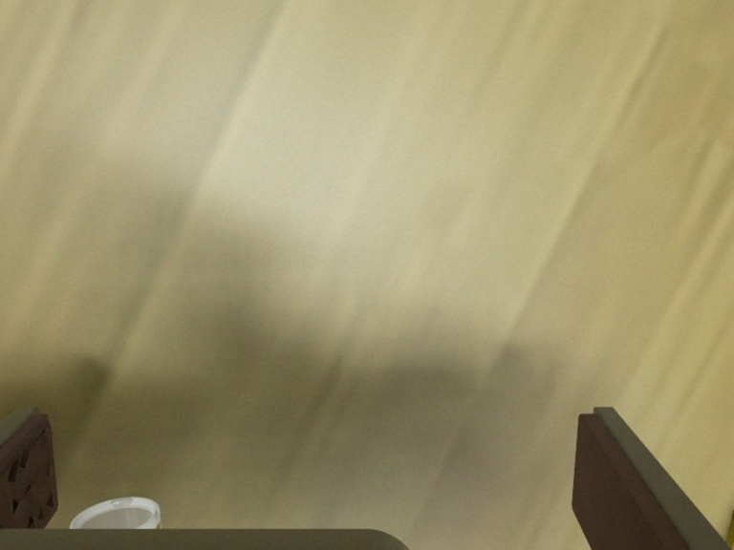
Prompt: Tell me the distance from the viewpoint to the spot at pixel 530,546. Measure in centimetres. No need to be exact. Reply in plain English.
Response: Somewhere near 21 centimetres.

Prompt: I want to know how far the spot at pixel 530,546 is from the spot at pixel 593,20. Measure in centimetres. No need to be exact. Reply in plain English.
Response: That's roughly 14 centimetres.

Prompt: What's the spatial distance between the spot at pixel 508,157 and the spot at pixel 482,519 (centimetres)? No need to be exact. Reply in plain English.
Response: Best guess: 10 centimetres.

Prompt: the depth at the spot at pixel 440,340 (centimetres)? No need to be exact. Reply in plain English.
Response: Maybe 19 centimetres.

